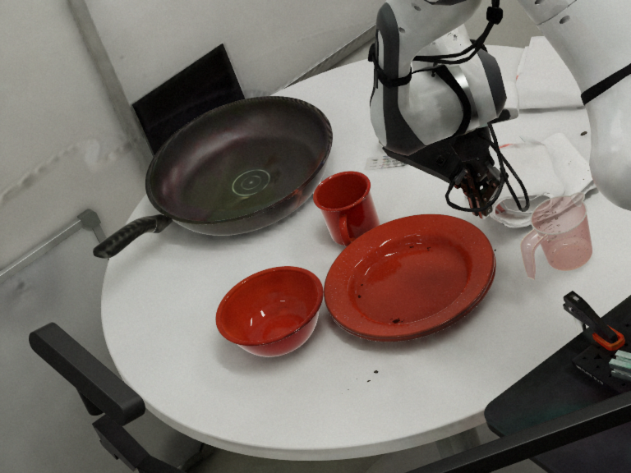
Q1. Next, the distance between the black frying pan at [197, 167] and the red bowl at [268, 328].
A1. It comes to 1.5 ft.

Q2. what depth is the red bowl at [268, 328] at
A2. I'd say 10.5 ft.

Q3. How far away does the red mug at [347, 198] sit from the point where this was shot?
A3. Around 11.0 ft.

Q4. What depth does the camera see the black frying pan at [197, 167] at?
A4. Roughly 11.7 ft from the viewpoint.

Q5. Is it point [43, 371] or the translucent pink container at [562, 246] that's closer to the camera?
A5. The translucent pink container at [562, 246], I think.

